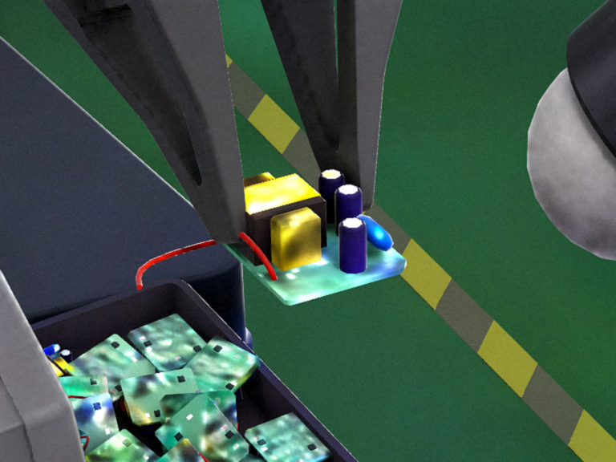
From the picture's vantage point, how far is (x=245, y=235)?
556 mm

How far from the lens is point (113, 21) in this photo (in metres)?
0.575

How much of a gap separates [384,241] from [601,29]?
30.9 cm

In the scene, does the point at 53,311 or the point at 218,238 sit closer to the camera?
the point at 218,238

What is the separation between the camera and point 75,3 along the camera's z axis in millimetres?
570

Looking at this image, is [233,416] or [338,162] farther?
[233,416]

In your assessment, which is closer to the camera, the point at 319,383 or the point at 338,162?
the point at 338,162

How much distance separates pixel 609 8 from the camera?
850 millimetres

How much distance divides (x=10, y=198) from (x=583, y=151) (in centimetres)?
60.3

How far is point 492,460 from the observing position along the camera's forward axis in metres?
2.427

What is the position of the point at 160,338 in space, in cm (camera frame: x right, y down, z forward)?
(-7.7, 5.6, 128.4)

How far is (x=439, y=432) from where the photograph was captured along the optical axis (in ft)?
8.067

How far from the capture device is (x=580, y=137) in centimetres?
84.7

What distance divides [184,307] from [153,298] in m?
0.017

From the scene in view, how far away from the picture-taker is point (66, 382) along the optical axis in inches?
49.17

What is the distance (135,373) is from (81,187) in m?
0.172

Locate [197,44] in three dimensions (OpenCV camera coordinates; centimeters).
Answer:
(-2.4, -4.1, 53.7)
